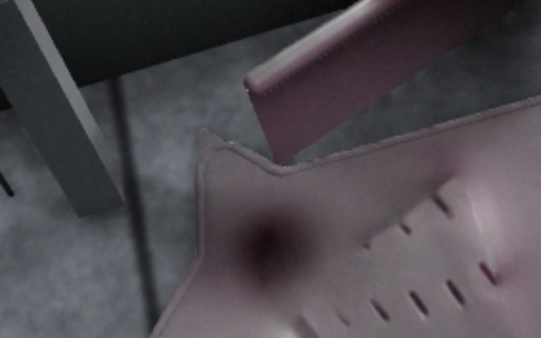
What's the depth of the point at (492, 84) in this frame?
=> 4.3 ft
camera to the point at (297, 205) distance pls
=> 4.1 ft
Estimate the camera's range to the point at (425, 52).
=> 4.3 ft
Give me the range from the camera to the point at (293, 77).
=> 4.0 ft
